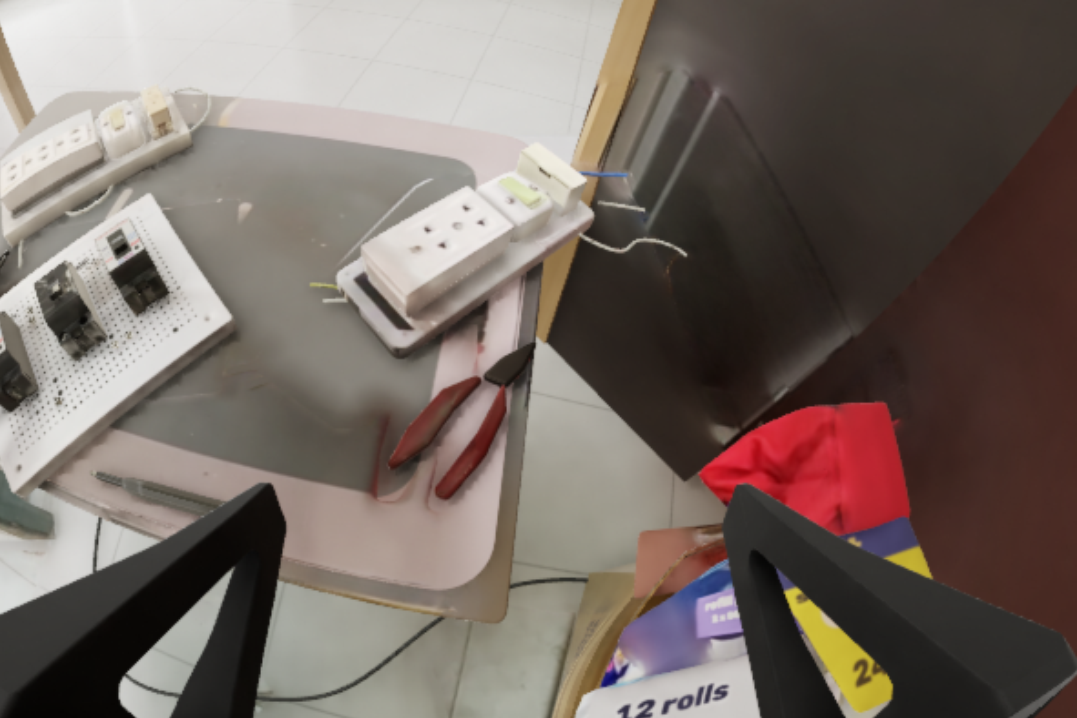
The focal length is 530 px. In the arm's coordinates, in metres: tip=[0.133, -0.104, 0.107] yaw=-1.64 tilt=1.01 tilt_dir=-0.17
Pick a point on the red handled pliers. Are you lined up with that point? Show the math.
Red handled pliers: at (478, 449)
Going straight down, the gripper lands at: (446, 581)
Offset right in the picture ≈ 0.016 m
Offset up in the picture ≈ 0.078 m
Picture right, in the arm's axes = (cos(yaw), sin(yaw)) = (cos(-1.64), sin(-1.64)) = (-0.069, -0.998)
Picture up, in the arm's axes = (-sin(yaw), cos(yaw)) = (0.998, -0.069)
Move = offset right · picture right + offset up · picture up = 0.016 · (-0.069, -0.998) + 0.078 · (0.998, -0.069) = (0.077, -0.021) m
New position = tip + move = (0.133, -0.104) + (0.077, -0.021) = (0.210, -0.125) m
Distance to move = √(0.077² + (-0.021)²) = 0.080 m
Lined up (within 0.02 m)? 0.080 ≥ 0.02, so no
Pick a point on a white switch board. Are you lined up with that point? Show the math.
White switch board: at (445, 283)
Going straight down, the gripper lands at: (446, 581)
Offset right in the picture ≈ -0.012 m
Offset up in the picture ≈ 0.183 m
Picture right, in the arm's axes = (cos(yaw), sin(yaw)) = (cos(-1.64), sin(-1.64)) = (-0.069, -0.998)
Picture up, in the arm's axes = (-sin(yaw), cos(yaw)) = (0.998, -0.069)
Move = offset right · picture right + offset up · picture up = -0.012 · (-0.069, -0.998) + 0.183 · (0.998, -0.069) = (0.183, -0.001) m
New position = tip + move = (0.133, -0.104) + (0.183, -0.001) = (0.316, -0.105) m
Distance to move = √(0.183² + (-0.001)²) = 0.183 m
Lined up (within 0.02 m)? 0.183 ≥ 0.02, so no
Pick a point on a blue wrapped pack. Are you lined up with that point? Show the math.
Blue wrapped pack: at (675, 646)
Going straight down, the gripper lands at: (446, 581)
Offset right in the picture ≈ 0.189 m
Offset up in the picture ≈ -0.052 m
Picture right, in the arm's axes = (cos(yaw), sin(yaw)) = (cos(-1.64), sin(-1.64)) = (-0.069, -0.998)
Picture up, in the arm's axes = (-sin(yaw), cos(yaw)) = (0.998, -0.069)
Move = offset right · picture right + offset up · picture up = 0.189 · (-0.069, -0.998) + (-0.052) · (0.998, -0.069) = (-0.065, -0.185) m
New position = tip + move = (0.133, -0.104) + (-0.065, -0.185) = (0.068, -0.289) m
Distance to move = √((-0.065)² + (-0.185)²) = 0.196 m
Lined up (within 0.02 m)? 0.196 ≥ 0.02, so no
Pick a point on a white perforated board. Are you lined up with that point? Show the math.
White perforated board: at (97, 314)
Going straight down, the gripper lands at: (446, 581)
Offset right in the picture ≈ -0.262 m
Offset up in the picture ≈ 0.142 m
Picture right, in the arm's axes = (cos(yaw), sin(yaw)) = (cos(-1.64), sin(-1.64)) = (-0.069, -0.998)
Picture up, in the arm's axes = (-sin(yaw), cos(yaw)) = (0.998, -0.069)
Move = offset right · picture right + offset up · picture up = -0.262 · (-0.069, -0.998) + 0.142 · (0.998, -0.069) = (0.160, 0.252) m
New position = tip + move = (0.133, -0.104) + (0.160, 0.252) = (0.293, 0.148) m
Distance to move = √(0.160² + 0.252²) = 0.299 m
Lined up (within 0.02 m)? 0.299 ≥ 0.02, so no
